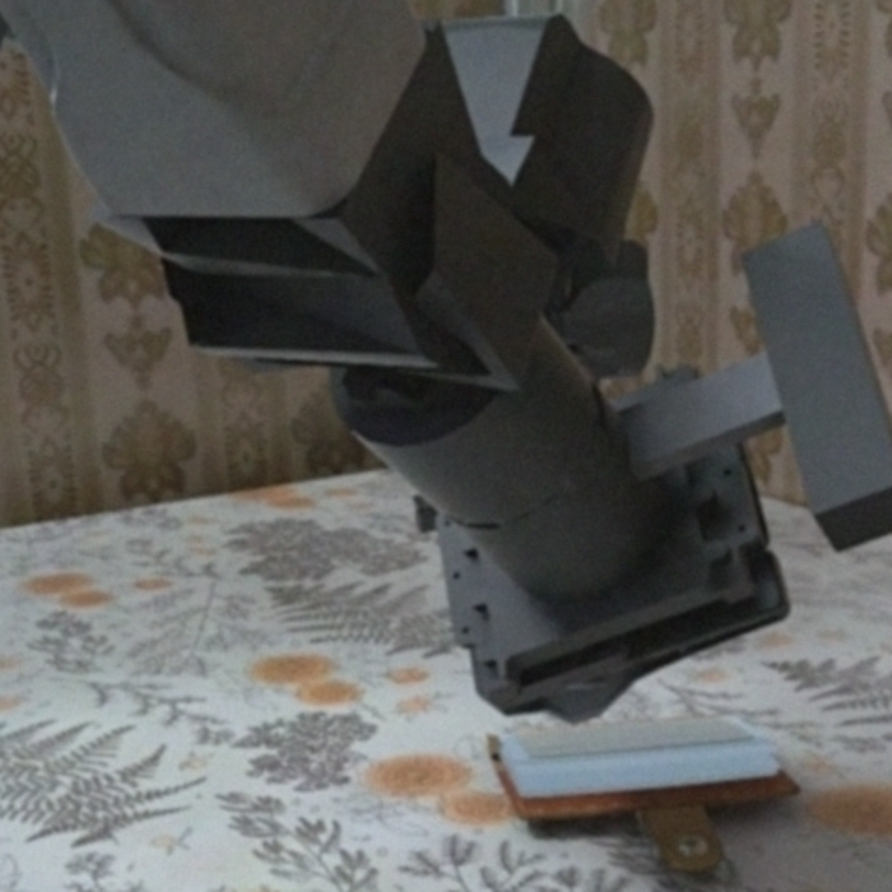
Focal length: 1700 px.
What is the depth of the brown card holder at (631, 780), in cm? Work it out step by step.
Physical span ~ 10.4 cm
Edge pixels: (512, 808), (800, 786)
Apparent span = sqrt((800 - 512)**2 + (808 - 786)**2) = 289 px
Distance from the camera = focal length * physical span / apparent span = 1700 * 10.4 / 289 = 61.2 cm
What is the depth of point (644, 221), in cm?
120.3
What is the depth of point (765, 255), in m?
0.487
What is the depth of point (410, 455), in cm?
43.1
